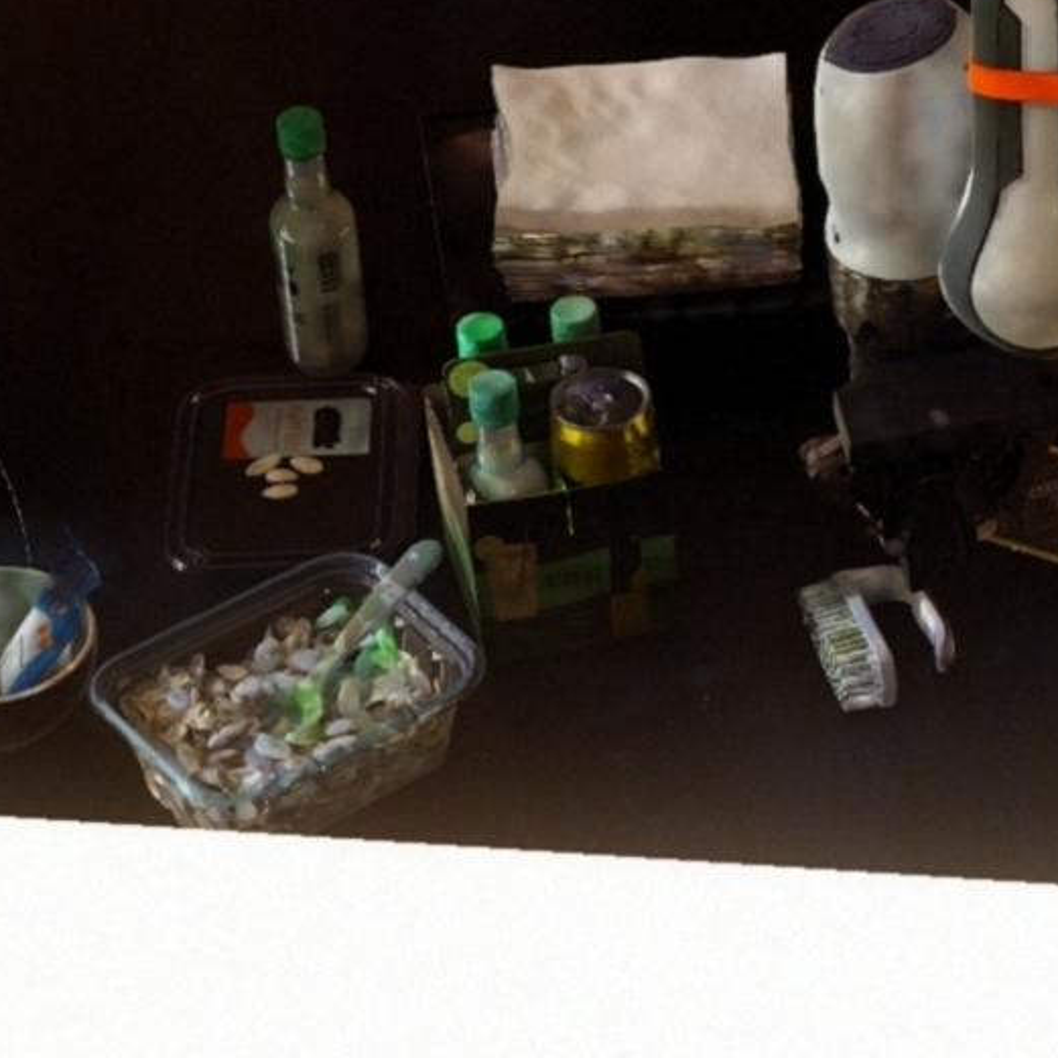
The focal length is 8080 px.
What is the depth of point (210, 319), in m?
4.610
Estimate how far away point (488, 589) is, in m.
4.314
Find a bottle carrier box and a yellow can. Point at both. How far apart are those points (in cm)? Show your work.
Bottle carrier box: pixel (563, 589), depth ~ 432.4 cm
Yellow can: pixel (610, 447), depth ~ 427.5 cm
Difference in the image plane ~ 8.2 cm
Depth difference = 432.4 - 427.5 = 4.9 cm
Total distance = sqrt(difference in the image plane**2 + depth difference**2) = sqrt(8.2**2 + 4.9**2) = 9.6 cm
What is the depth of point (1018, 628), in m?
4.349
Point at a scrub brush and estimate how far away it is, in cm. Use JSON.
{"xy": [860, 642], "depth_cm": 429.0}
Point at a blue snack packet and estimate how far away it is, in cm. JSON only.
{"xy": [76, 573], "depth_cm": 431.6}
